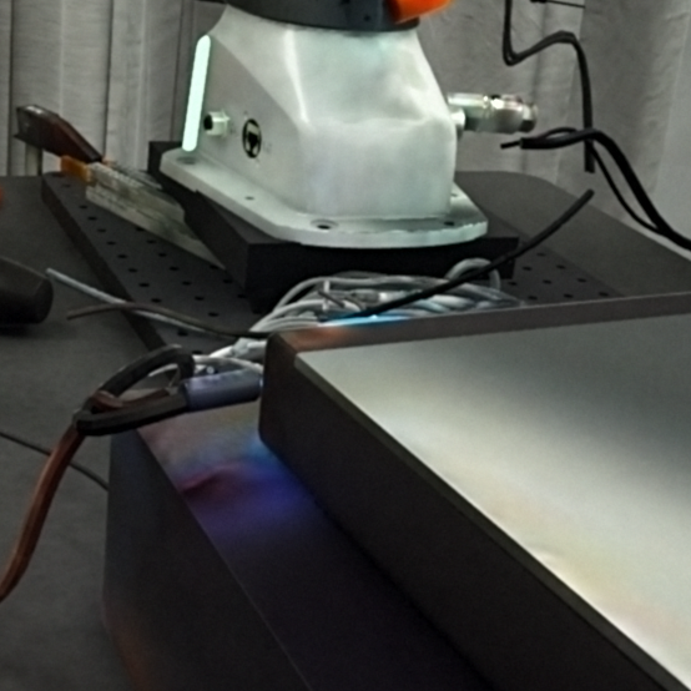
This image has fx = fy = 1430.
**Question:** Estimate the real-world distance between pixel (483, 9) and pixel (629, 513). No need to be exact.
**Answer:** The real-world distance between pixel (483, 9) and pixel (629, 513) is approximately 121 cm.

**Question:** What is the depth separation between pixel (245, 132) and pixel (483, 9), the farther of the two? No need to be exact.
**Answer:** The front-to-back separation from pixel (245, 132) back to pixel (483, 9) is 65 cm.

**Question:** Depth to pixel (490, 439), please. No need to be exact.
**Answer:** Pixel (490, 439) lies at roughly 39 cm from the camera.

